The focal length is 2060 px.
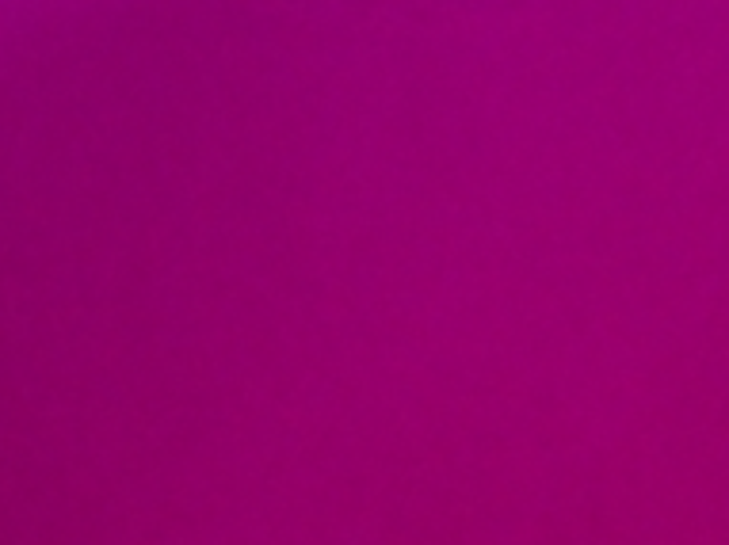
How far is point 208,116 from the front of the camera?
0.113 m

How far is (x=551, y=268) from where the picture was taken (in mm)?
128

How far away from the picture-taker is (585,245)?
0.126 meters

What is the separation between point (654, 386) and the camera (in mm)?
133

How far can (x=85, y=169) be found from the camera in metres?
0.110

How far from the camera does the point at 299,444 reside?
0.436 feet
